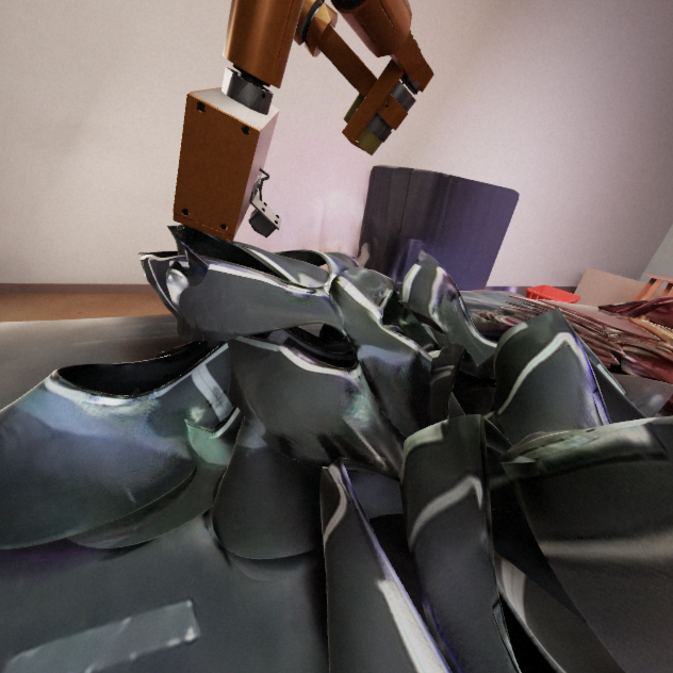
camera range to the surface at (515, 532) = 21.1 centimeters
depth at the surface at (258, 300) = 23.4 centimeters
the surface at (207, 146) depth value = 20.2 centimeters
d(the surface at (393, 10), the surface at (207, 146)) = 27.8 centimeters
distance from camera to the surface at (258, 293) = 23.5 centimeters
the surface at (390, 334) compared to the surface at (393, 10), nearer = the surface at (390, 334)
